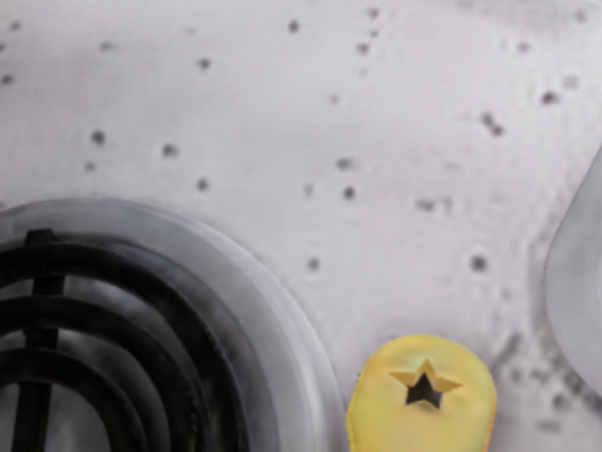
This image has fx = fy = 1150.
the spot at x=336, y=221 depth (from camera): 25.1 cm
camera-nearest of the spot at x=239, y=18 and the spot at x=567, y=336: the spot at x=567, y=336
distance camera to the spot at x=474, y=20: 26.1 cm
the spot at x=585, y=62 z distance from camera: 24.8 cm
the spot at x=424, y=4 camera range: 26.6 cm
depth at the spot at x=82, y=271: 24.6 cm
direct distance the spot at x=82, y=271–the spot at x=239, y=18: 7.7 cm
